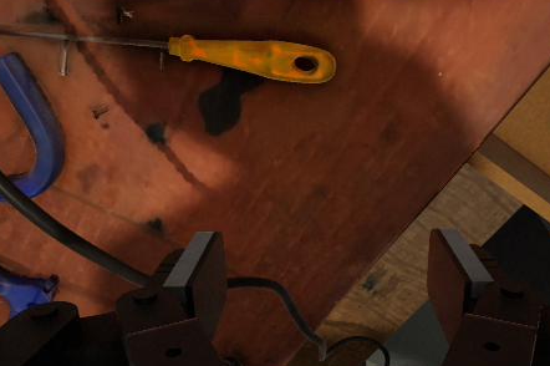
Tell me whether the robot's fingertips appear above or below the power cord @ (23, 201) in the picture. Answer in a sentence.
In the picture, the robot's fingertips are below the power cord @ (23, 201).
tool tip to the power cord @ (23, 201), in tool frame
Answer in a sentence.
In the end effector's own frame, reaching the power cord @ (23, 201) takes a move of 92 mm to the left, 15 mm up and 15 mm forward.
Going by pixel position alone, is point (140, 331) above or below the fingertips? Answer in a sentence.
Point (140, 331) appears below the fingertips in the 2D image.
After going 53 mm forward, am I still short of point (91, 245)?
no
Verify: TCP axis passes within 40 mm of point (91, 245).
no
